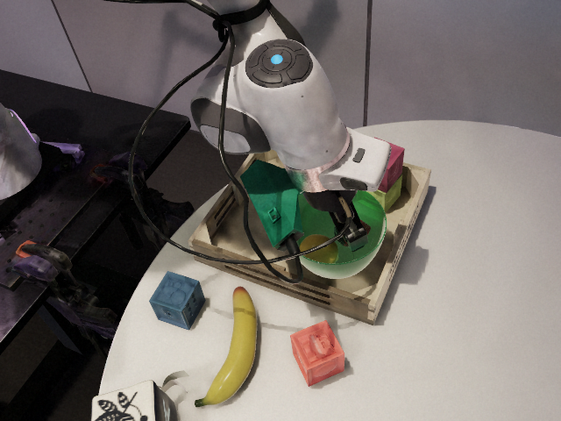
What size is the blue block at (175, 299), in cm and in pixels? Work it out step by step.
True span ≈ 7.4 cm
Opposite edges: (156, 289), (199, 311)
Apparent span = √((199 − 156)² + (311 − 289)²) = 48 px
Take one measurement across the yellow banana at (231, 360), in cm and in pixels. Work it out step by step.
True span ≈ 14.8 cm
Opposite edges: (216, 404), (252, 301)
Apparent span = √((252 − 216)² + (404 − 301)²) = 109 px
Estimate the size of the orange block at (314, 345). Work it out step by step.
True span ≈ 7.5 cm
Opposite edges: (306, 327), (329, 376)
Apparent span = √((329 − 306)² + (376 − 327)²) = 54 px
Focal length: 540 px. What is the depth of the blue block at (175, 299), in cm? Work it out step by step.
Depth = focal length × true span / apparent span = 540 × 7.4 / 48 = 83.2 cm
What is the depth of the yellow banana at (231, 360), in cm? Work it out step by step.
Depth = focal length × true span / apparent span = 540 × 14.8 / 109 = 73.3 cm
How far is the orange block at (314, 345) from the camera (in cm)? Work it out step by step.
Depth = focal length × true span / apparent span = 540 × 7.5 / 54 = 75.0 cm
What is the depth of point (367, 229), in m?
0.81
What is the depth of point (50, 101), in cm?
113.4
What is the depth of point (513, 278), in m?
0.80
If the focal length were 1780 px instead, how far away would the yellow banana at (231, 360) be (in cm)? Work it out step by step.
Depth = focal length × true span / apparent span = 1780 × 14.8 / 109 = 241.7 cm
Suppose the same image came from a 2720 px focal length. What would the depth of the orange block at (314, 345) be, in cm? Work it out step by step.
Depth = focal length × true span / apparent span = 2720 × 7.5 / 54 = 377.8 cm
